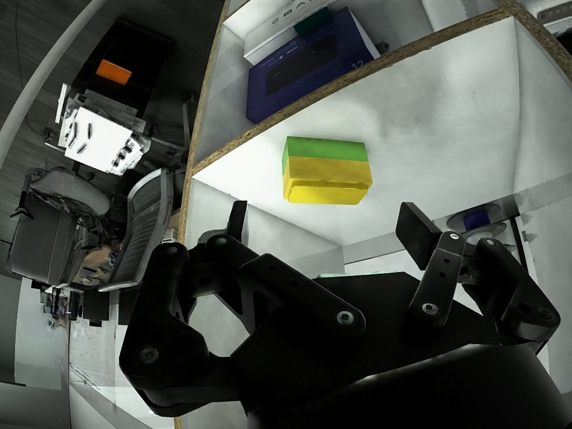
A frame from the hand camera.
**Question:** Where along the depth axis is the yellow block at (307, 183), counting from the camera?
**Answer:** 20.4 cm.

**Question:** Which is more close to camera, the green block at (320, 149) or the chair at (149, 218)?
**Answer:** The green block.

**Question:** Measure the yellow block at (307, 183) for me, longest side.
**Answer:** 6.9 cm.

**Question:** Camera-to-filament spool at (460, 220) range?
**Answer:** 86.7 cm.

